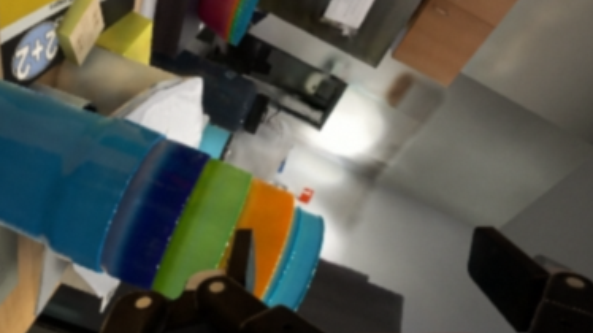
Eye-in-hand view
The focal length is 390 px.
Along its own axes, the gripper should go toward the blue plastic tumbler @ [3, 151] by 16.3 cm left and 2.8 cm up.
The gap between the jaw tips and the light blue cup @ [311, 240] is about 6.2 cm.
Along the gripper's pointing direction, the blue plastic tumbler @ [3, 151] lies ahead of the fingertips by 3.4 cm.
The sideways correction needed to align the end effector with the green plastic tumbler @ [195, 237] is 7.5 cm left.
Straight-line range from the fingertips to the navy tumbler @ [133, 251]: 11.0 cm.
As shown by the wrist cam, the gripper reaches the green plastic tumbler @ [195, 237] in aim by moving down.
The spot at [116, 7] sits 39.8 cm from the gripper's fingertips.
In the wrist camera image, the vertical offset of the spot at [257, 276] from the gripper's pointing line is 3.7 cm down.
